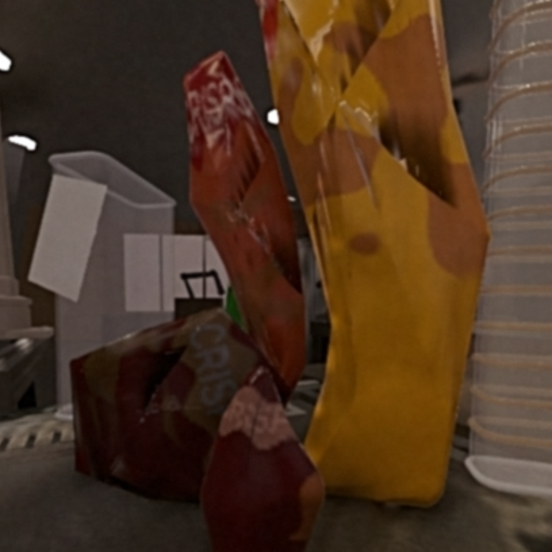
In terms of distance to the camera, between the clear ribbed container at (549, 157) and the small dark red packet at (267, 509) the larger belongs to the clear ribbed container.
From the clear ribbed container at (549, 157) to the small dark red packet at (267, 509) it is 15 cm.
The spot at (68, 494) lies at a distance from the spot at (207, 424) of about 7 cm.
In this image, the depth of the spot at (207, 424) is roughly 12 cm.
